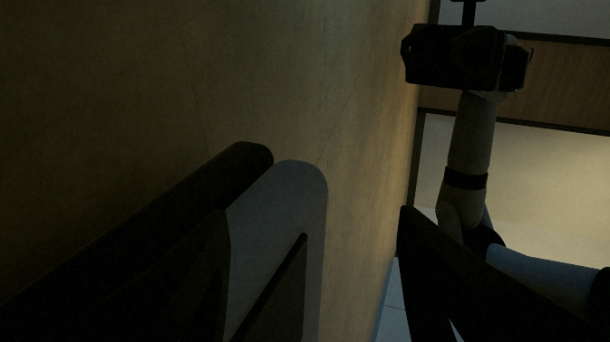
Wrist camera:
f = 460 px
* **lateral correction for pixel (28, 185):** left: 9 in
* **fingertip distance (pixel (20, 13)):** 14 in
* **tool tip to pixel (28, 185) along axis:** 9 in
